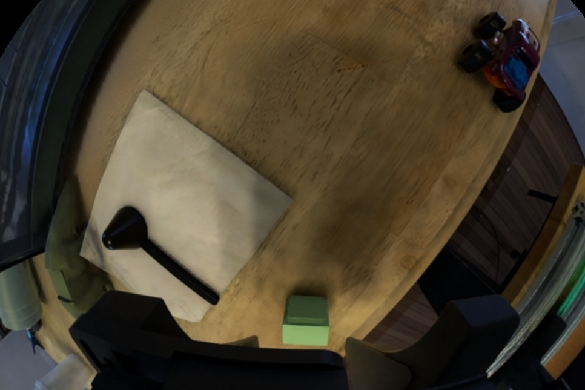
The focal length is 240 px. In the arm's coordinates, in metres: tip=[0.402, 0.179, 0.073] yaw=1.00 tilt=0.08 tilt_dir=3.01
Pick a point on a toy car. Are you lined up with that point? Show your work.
Toy car: pixel (510, 63)
Going straight down, the gripper lands at: (302, 333)
Offset right in the image ≈ 0.117 m
Offset up in the image ≈ 0.186 m
Image right, in the arm's axes = (cos(yaw), sin(yaw)) = (cos(1.00), sin(1.00)) = (0.540, 0.841)
Image up, in the arm's axes = (-sin(yaw), cos(yaw)) = (-0.841, 0.540)
Move = offset right × image right + offset up × image up = 0.117 × (0.540, 0.841) + 0.186 × (-0.841, 0.540) = (-0.093, 0.199) m
Goal = tip + move = (0.402, 0.179) + (-0.093, 0.199) = (0.309, 0.378) m
Distance to move = √((-0.093)² + 0.199²) = 0.220 m
Lined up (within 0.02 m)? 0.220 ≥ 0.02, so no
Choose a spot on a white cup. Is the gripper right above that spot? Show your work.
White cup: pixel (73, 366)
Going straight down, the gripper lands at: (302, 333)
Offset right in the image ≈ -0.402 m
Offset up in the image ≈ -0.195 m
Image right, in the arm's axes = (cos(yaw), sin(yaw)) = (cos(1.00), sin(1.00)) = (0.540, 0.841)
Image up, in the arm's axes = (-sin(yaw), cos(yaw)) = (-0.841, 0.540)
Move = offset right × image right + offset up × image up = -0.402 × (0.540, 0.841) + (-0.195) × (-0.841, 0.540) = (-0.053, -0.443) m
Goal = tip + move = (0.402, 0.179) + (-0.053, -0.443) = (0.349, -0.264) m
Distance to move = √((-0.053)² + (-0.443)²) = 0.446 m
Lined up (within 0.02 m)? 0.446 ≥ 0.02, so no
